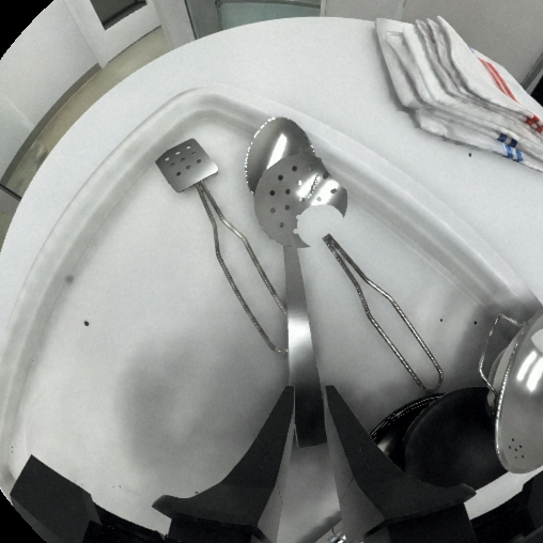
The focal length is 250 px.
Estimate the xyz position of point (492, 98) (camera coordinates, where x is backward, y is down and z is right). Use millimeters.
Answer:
(-96, -121, 146)

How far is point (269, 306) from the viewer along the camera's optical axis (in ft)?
0.41

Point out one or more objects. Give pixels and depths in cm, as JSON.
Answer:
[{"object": "perforated steel utensil", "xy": [277, 217], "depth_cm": 13.0}, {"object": "folded towel", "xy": [499, 106], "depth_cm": 10.0}, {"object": "steel spoon", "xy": [298, 376], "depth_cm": 11.3}, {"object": "small steel spatula", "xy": [167, 170], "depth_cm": 14.7}, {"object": "steel bowl strainer", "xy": [526, 415], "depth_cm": 8.1}]

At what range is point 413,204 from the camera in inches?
4.35

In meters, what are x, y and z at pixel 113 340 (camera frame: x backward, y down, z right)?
(-0.127, 0.040, -0.095)

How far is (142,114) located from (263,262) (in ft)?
0.61

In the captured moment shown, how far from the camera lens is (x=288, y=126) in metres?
0.12

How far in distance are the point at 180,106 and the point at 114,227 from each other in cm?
9.3

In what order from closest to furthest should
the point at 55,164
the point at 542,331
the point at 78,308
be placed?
the point at 542,331 → the point at 78,308 → the point at 55,164

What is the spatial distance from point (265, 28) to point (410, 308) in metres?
0.34

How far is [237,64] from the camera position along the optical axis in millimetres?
187

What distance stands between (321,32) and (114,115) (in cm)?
24.4

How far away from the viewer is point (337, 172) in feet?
0.41

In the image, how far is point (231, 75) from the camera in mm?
182

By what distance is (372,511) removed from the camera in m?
0.04

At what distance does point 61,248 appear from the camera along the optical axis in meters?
0.13

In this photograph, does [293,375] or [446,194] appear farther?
[446,194]
